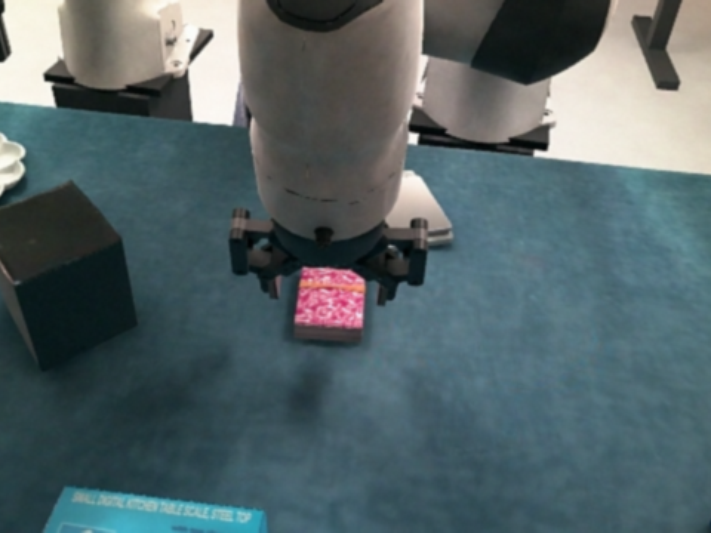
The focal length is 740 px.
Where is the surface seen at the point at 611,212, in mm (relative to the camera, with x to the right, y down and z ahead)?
(275, -58, 817)

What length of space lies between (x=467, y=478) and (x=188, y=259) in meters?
0.340

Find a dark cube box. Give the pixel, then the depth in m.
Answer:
(89, 296), 0.590 m

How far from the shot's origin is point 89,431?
558mm

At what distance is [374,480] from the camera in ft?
1.779

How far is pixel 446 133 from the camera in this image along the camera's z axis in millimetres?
923

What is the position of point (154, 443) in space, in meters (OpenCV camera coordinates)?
(-0.152, 0.134, 0.554)

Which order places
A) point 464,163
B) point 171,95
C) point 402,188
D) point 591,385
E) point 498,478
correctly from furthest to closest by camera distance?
point 171,95
point 464,163
point 402,188
point 591,385
point 498,478

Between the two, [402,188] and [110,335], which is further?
[402,188]

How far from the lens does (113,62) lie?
0.954 meters

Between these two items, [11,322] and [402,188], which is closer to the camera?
[11,322]

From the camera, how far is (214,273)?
27.80 inches

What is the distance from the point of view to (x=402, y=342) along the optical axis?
650 millimetres

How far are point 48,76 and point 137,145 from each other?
22.3 cm

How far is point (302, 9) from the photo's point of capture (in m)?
0.294

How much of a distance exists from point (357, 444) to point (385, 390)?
60 millimetres

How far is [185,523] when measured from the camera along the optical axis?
44.3cm

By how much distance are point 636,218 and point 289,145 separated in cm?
56.1
